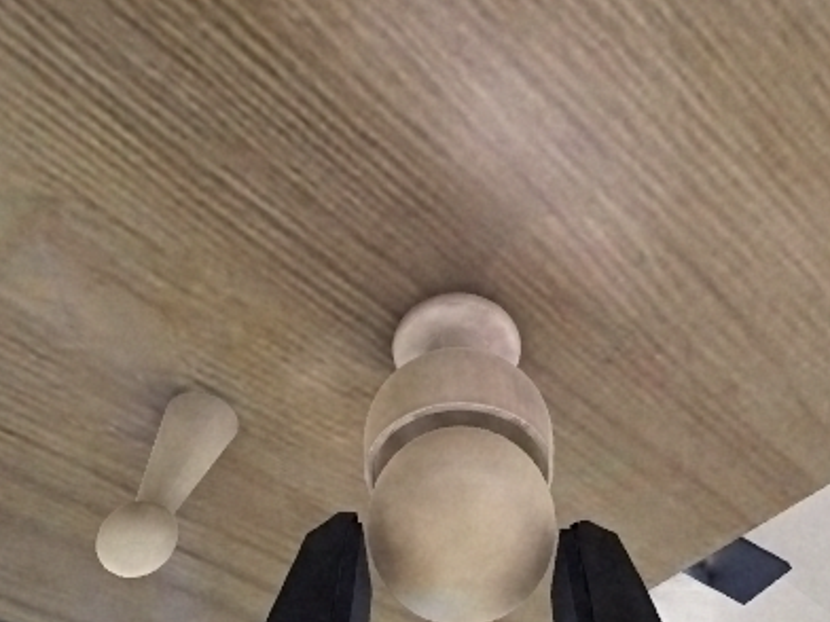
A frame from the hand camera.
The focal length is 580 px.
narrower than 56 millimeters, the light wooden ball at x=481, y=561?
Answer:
Yep
